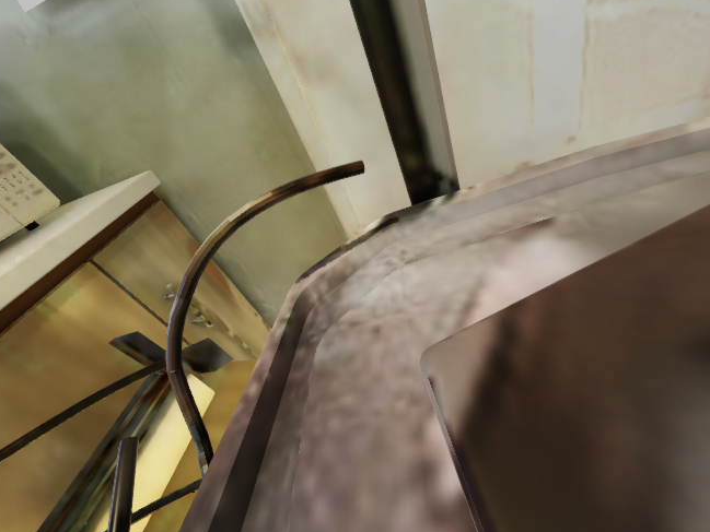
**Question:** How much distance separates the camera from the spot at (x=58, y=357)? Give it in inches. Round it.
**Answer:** 21

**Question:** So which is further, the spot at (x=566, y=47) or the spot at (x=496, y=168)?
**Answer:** spot at (x=496, y=168)

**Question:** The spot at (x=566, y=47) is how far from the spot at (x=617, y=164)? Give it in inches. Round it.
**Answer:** 22

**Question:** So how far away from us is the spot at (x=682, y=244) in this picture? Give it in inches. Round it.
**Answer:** 3

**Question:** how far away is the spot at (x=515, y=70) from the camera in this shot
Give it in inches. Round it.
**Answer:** 22

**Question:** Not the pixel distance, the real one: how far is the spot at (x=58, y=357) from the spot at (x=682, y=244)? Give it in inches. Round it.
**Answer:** 29

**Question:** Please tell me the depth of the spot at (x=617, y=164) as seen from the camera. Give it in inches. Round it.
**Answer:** 6

